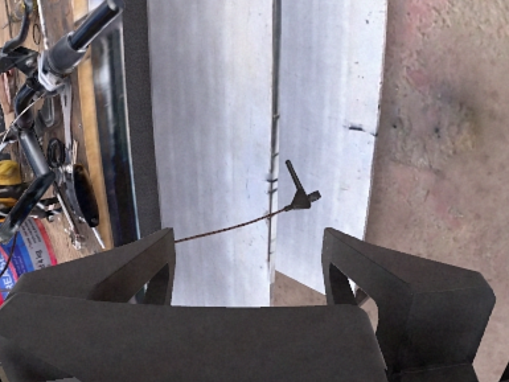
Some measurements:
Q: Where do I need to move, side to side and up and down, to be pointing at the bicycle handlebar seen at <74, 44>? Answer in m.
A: left by 0.190 meters and up by 0.038 meters
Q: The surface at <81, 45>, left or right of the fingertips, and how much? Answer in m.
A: left by 0.183 meters
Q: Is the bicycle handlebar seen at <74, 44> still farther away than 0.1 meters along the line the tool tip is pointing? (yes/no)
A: yes
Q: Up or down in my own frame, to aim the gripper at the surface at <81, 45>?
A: up
